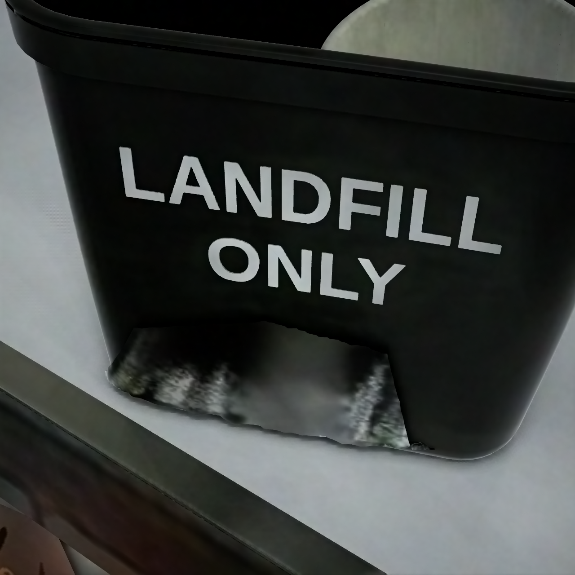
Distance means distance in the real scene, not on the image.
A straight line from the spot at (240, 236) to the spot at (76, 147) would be 5.5 centimetres long.
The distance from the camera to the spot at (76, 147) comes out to 26.7 centimetres.
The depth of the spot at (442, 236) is 25.7 centimetres.
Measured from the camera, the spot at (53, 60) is 24.0 centimetres away.
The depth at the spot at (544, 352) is 29.2 centimetres.
